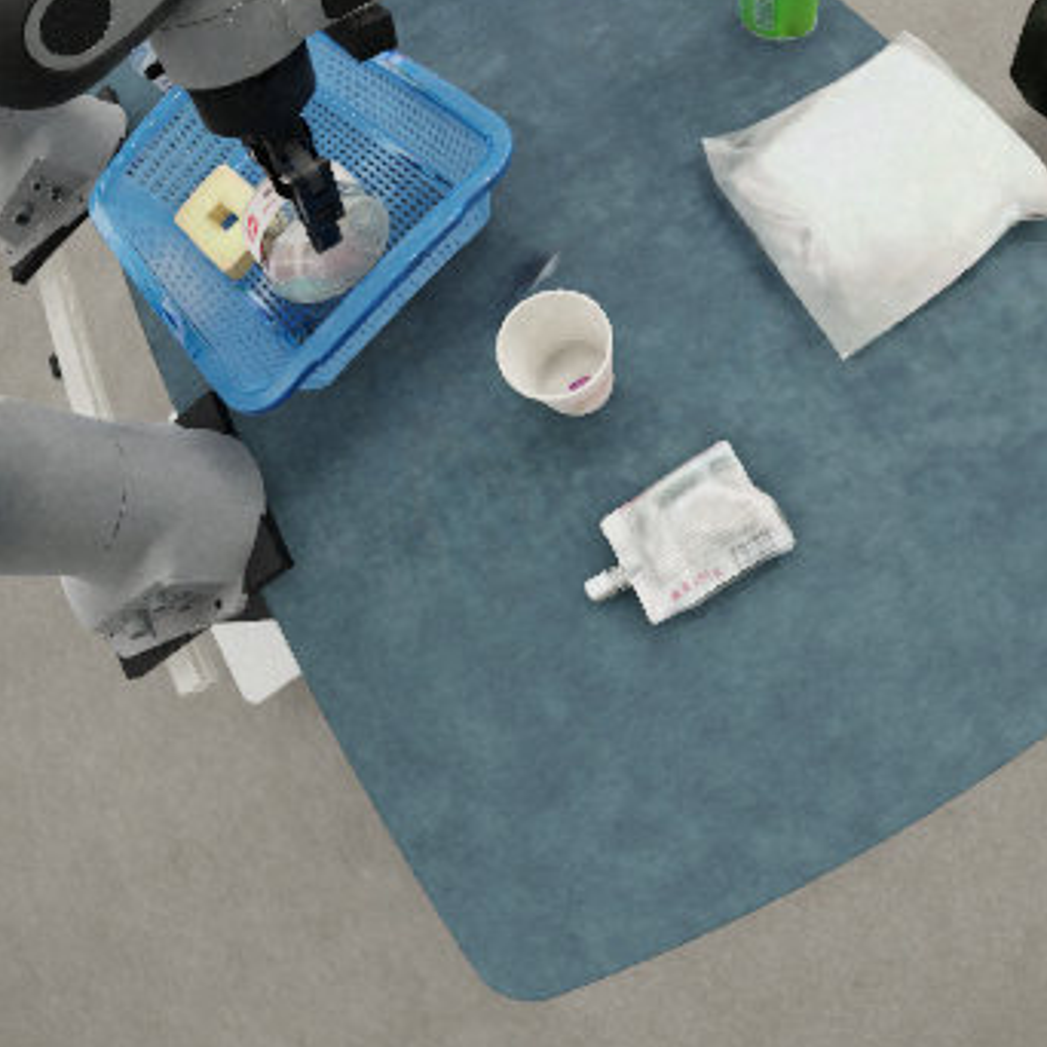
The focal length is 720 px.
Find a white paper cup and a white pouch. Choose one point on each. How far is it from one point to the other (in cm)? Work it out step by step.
White paper cup: pixel (564, 338), depth ~ 47.0 cm
White pouch: pixel (690, 518), depth ~ 44.6 cm
Difference across the image ~ 15.0 cm
Depth difference = 47.0 - 44.6 = 2.4 cm
Straight-line distance = sqrt(difference across the image**2 + depth difference**2) = sqrt(15.0**2 + 2.4**2) = 15.2 cm
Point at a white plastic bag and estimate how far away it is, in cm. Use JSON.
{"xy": [864, 148], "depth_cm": 39.6}
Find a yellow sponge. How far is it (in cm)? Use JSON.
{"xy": [206, 212], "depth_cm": 53.8}
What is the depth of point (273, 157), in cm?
35.9
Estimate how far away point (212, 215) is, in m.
0.542
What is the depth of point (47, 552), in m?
0.357
